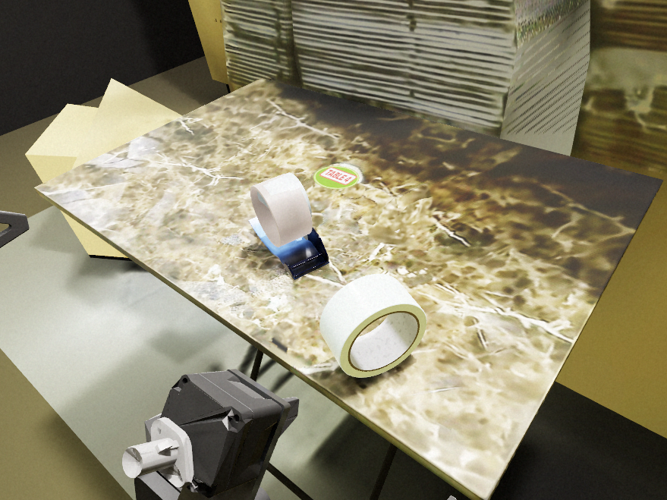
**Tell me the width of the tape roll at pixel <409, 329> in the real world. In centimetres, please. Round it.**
roughly 9 centimetres

